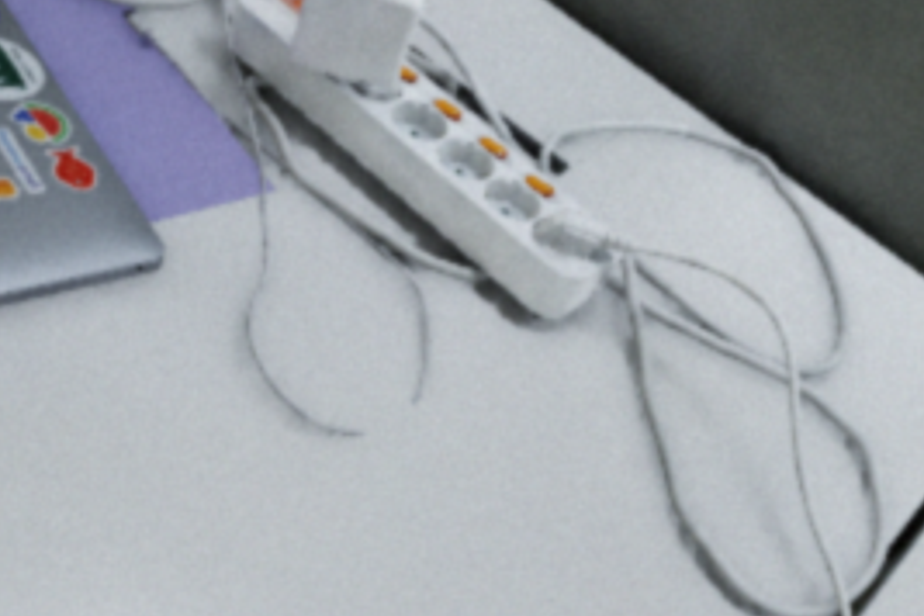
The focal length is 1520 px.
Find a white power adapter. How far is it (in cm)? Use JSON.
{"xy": [361, 5], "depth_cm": 94.9}
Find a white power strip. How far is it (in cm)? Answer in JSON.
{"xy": [451, 178], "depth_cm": 97.0}
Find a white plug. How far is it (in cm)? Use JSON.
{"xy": [565, 237], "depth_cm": 95.1}
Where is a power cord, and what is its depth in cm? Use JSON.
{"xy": [707, 548], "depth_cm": 89.1}
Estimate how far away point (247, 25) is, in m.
1.025
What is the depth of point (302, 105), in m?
1.026
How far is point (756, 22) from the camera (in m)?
1.121
